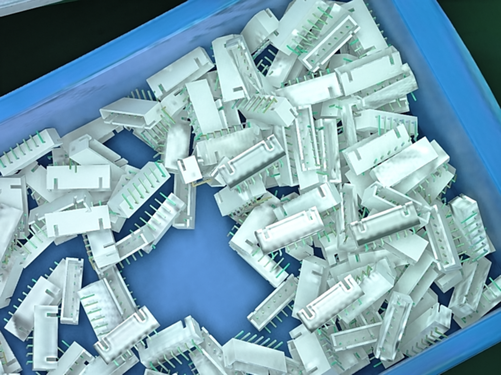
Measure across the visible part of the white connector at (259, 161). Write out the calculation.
Real span ≈ 2.0 cm
Edges: (225, 183), (282, 147)
Apparent span = √((282 − 225)² + (183 − 147)²) = 67 px
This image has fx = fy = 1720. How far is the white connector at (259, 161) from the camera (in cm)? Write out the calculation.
Distance = focal length × real span ÷ apparent span = 1720 × 2.0 ÷ 67 = 51.3 cm
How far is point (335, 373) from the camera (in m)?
0.524
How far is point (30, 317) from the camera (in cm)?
53.8
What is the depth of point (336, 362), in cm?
52.4
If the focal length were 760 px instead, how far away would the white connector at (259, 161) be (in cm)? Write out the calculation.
Distance = focal length × real span ÷ apparent span = 760 × 2.0 ÷ 67 = 22.7 cm
